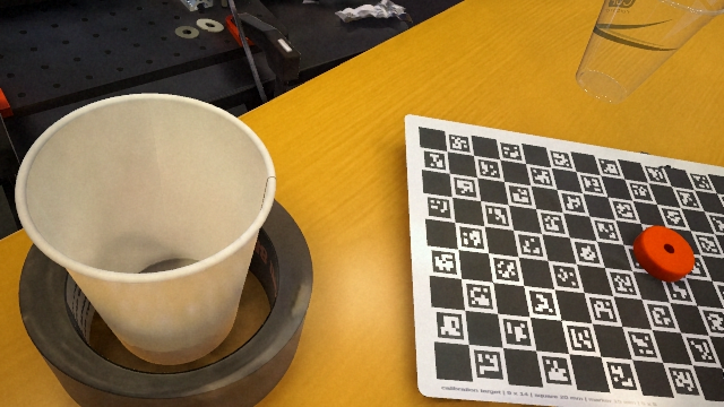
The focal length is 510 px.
direct distance the white cup at (x=170, y=164)–the orange disc at (x=669, y=257)	30.9 centimetres
more distant: the orange disc at (x=669, y=257) or the white cup at (x=170, y=164)	the orange disc
lens-to-spot at (x=380, y=293) distance	30.2 centimetres
the spot at (x=458, y=8) depth value	53.9 centimetres
